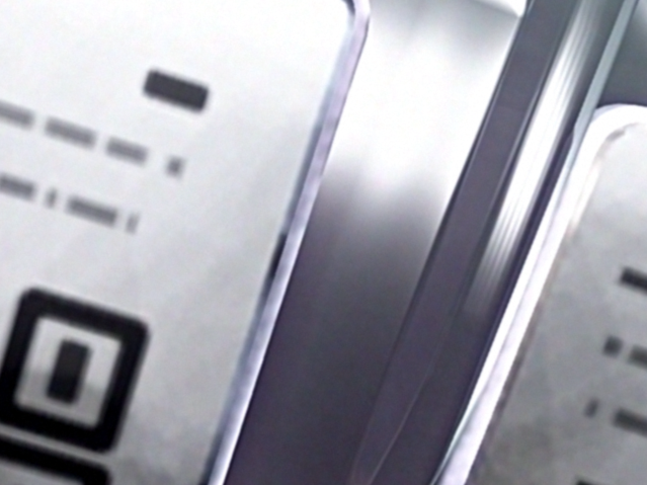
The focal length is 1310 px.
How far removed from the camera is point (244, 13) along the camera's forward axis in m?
0.135

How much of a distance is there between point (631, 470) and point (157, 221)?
5.9cm

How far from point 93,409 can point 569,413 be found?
0.052 m

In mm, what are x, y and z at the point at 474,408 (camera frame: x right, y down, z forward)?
(17, 18, 144)

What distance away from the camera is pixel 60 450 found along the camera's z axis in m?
0.141

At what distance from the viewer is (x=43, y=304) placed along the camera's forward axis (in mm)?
139

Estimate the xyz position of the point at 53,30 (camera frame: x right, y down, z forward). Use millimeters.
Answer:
(-28, -22, 135)

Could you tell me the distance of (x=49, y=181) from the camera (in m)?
0.137

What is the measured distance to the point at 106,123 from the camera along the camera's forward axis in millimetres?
136

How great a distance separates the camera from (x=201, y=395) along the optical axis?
140 mm

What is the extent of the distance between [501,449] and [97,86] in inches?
2.29

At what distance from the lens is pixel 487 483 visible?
14.3 cm

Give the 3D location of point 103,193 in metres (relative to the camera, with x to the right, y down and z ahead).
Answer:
(-0.023, -0.005, 0.137)

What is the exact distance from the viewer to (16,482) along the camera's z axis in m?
0.141

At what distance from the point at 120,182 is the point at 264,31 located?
22 mm

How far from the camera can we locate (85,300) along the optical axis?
13.9 cm

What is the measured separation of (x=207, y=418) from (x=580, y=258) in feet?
0.144

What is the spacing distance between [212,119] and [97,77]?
0.041ft
